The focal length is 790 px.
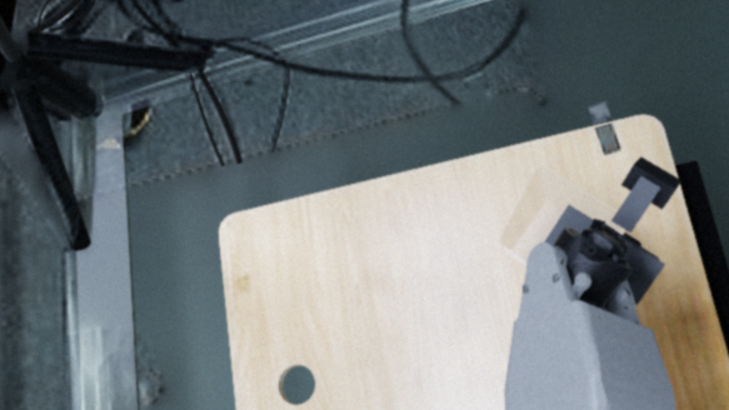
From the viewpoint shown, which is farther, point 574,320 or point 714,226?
point 714,226

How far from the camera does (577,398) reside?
52.9 cm

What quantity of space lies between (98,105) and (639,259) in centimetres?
151.4

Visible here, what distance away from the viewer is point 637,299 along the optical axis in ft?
2.369

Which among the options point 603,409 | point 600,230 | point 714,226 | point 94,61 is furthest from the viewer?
point 94,61

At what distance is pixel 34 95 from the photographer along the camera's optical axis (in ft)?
5.295

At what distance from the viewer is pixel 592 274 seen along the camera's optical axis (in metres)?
0.595

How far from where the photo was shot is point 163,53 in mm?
1778

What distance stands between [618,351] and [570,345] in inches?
1.36

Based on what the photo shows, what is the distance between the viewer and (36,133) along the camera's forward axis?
1651mm

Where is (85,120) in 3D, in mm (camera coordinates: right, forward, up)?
(-678, 1927, 205)

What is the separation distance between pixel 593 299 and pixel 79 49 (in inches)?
54.50

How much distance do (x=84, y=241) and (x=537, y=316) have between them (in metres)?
1.464

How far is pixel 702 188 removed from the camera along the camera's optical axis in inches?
38.34

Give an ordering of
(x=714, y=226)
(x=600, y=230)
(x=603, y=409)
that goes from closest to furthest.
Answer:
(x=603, y=409) < (x=600, y=230) < (x=714, y=226)

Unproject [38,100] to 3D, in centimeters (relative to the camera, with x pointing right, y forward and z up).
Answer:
(-66.9, 162.5, 21.4)

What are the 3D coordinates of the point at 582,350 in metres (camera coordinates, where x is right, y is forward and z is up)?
(0.150, 0.539, -0.100)

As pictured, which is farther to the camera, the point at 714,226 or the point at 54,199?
the point at 54,199

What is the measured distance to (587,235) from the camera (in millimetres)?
610

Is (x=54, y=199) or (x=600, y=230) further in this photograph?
(x=54, y=199)

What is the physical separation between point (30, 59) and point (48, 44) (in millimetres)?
73

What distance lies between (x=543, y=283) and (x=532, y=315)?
26 millimetres

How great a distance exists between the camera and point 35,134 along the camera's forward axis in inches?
65.06
